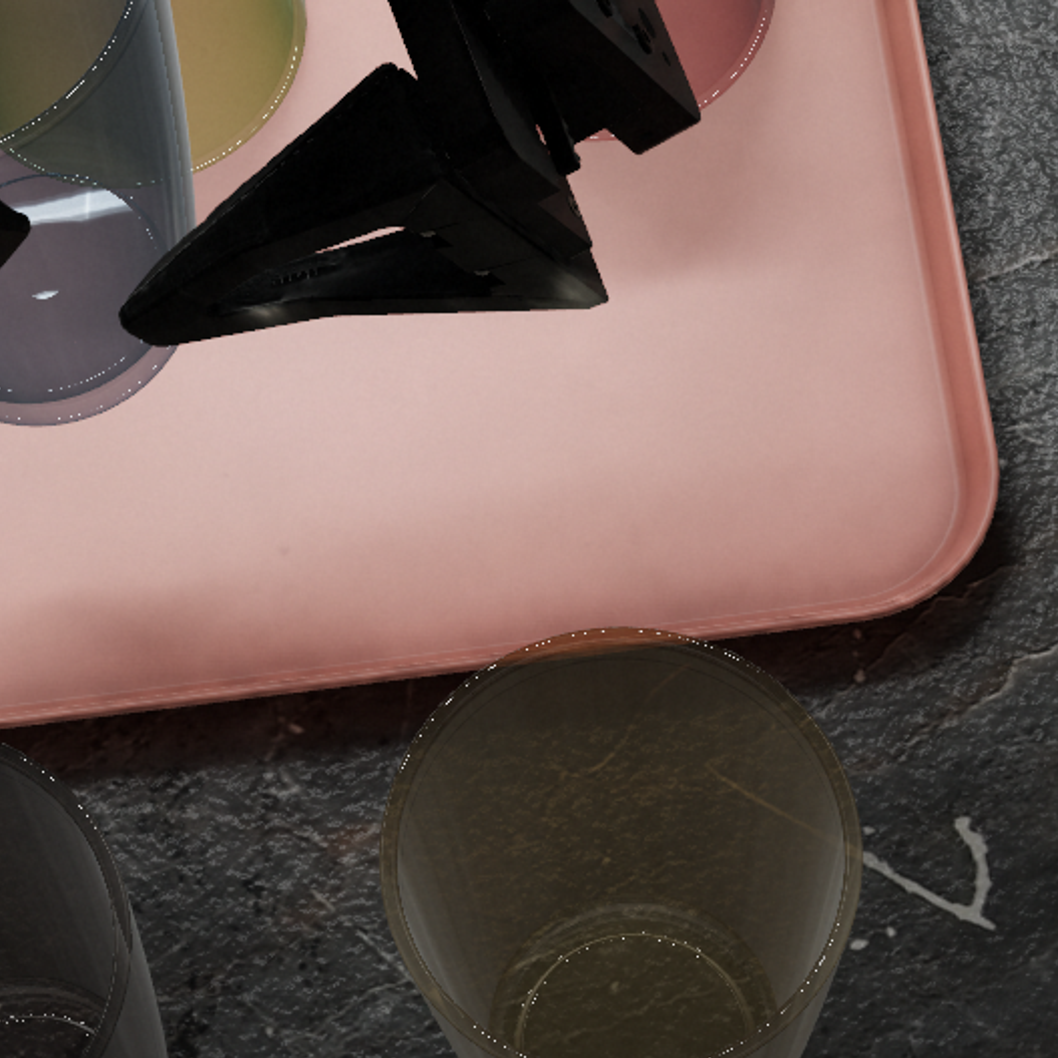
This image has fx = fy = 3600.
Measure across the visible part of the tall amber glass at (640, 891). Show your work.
Physical size ≈ 8.3 cm
Endpoints: (381, 891), (859, 891)
Size in pixels = 859 − 381 = 478 px
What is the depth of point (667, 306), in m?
0.82
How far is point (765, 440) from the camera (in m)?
0.81
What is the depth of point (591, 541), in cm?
80.0
